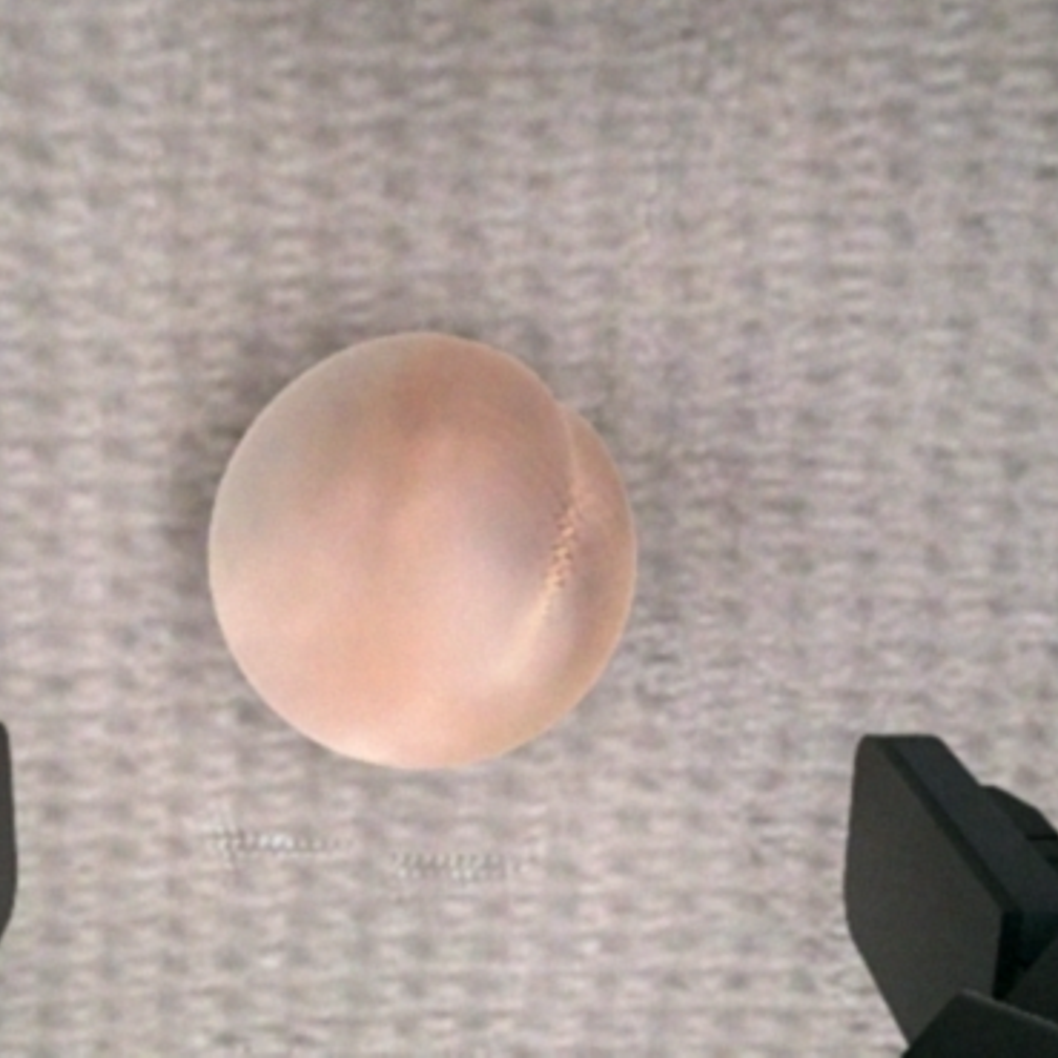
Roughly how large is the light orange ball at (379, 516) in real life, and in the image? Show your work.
Physical size: about 5.9 cm
Edge pixels: (268, 404), (571, 708)
Apparent size = sqrt((571 - 268)^2 + (708 - 404)^2) = 429 px
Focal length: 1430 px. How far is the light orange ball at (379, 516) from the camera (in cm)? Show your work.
Depth = focal length * physical size / apparent size = 1430 * 5.9 / 429 = 19.7 cm
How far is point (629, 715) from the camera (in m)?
0.25
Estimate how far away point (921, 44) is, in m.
0.22
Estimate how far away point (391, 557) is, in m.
0.18
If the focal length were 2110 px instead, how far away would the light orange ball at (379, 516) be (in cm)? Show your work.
Depth = focal length * physical size / apparent size = 2110 * 5.9 / 429 = 29.0 cm
